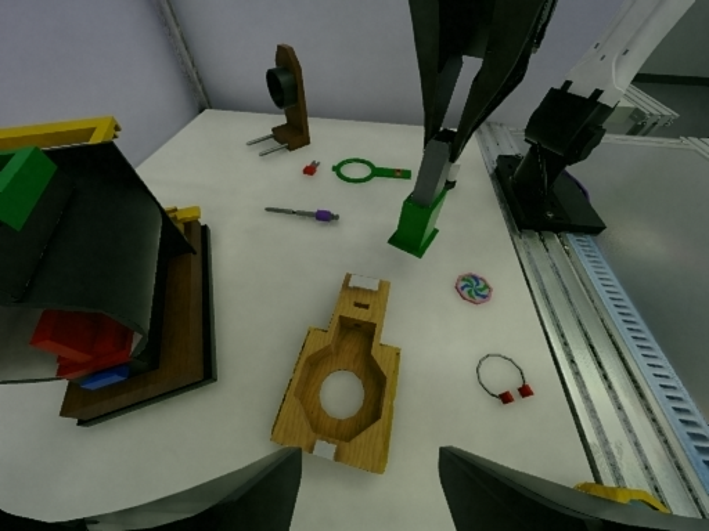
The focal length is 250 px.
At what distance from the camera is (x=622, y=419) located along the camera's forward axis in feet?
0.840

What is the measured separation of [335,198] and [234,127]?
1.226ft

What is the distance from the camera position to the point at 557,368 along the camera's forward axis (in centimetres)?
28.6

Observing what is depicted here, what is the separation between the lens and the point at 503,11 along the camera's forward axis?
4.95 inches

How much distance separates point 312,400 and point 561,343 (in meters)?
0.303

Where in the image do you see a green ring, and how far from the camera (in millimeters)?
(374, 172), 499 millimeters

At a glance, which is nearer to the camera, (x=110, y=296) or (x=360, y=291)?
(x=110, y=296)

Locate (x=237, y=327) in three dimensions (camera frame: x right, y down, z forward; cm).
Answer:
(-14.2, 7.5, 30.2)

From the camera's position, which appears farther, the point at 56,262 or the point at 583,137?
the point at 583,137

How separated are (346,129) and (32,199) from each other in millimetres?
584

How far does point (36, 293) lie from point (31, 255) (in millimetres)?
24

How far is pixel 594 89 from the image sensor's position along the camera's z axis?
30.5cm

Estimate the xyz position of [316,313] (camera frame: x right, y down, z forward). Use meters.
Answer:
(-0.048, 0.061, 0.316)

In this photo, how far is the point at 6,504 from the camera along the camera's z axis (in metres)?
0.206

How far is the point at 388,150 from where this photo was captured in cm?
56.2

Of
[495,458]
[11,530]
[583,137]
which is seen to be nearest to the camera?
[11,530]

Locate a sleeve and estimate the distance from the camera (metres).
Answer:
(418,230), 0.272 metres

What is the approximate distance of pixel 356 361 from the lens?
0.906ft

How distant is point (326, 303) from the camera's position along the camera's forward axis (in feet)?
1.063

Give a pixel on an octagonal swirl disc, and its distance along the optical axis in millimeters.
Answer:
(479,289), 336 millimeters
